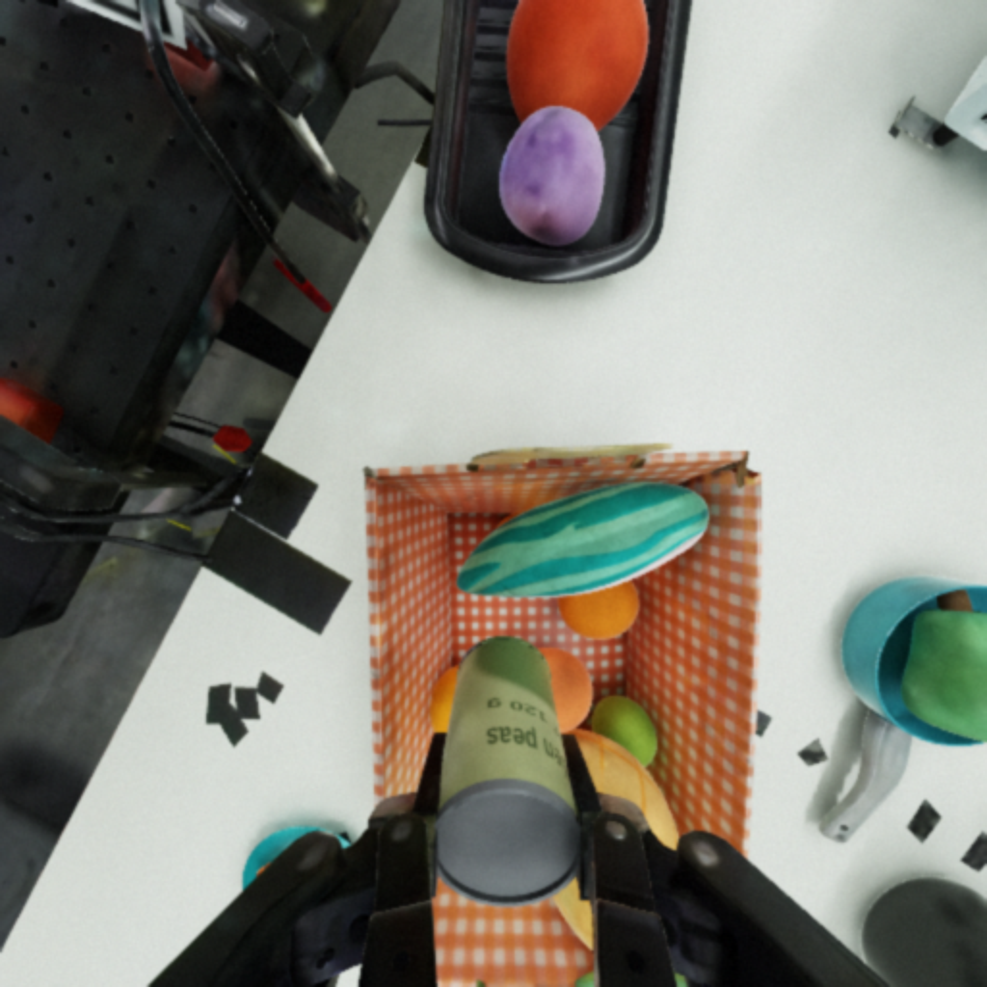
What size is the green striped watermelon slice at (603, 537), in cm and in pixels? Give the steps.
Physical size ~ 12.6 cm
Edges: (459, 573), (709, 511)
Apparent size = sqrt((709 - 459)**2 + (573 - 511)**2) = 258 px
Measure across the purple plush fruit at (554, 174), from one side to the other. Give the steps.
Physical size ~ 5.7 cm
Edges: (503, 162), (603, 187)
Apparent size = sqrt((603 - 503)**2 + (187 - 162)**2) = 103 px
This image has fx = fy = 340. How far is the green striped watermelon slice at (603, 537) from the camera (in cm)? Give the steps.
Distance = focal length * physical size / apparent size = 340 * 12.6 / 258 = 16.6 cm
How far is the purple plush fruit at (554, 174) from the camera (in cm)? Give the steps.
Distance = focal length * physical size / apparent size = 340 * 5.7 / 103 = 18.8 cm
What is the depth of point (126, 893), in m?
0.281
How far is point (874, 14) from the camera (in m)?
0.238
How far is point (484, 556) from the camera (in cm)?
16.9
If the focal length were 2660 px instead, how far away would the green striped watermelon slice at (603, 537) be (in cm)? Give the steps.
Distance = focal length * physical size / apparent size = 2660 * 12.6 / 258 = 129.9 cm
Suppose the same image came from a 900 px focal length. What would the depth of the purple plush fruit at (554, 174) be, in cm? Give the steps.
Distance = focal length * physical size / apparent size = 900 * 5.7 / 103 = 49.8 cm
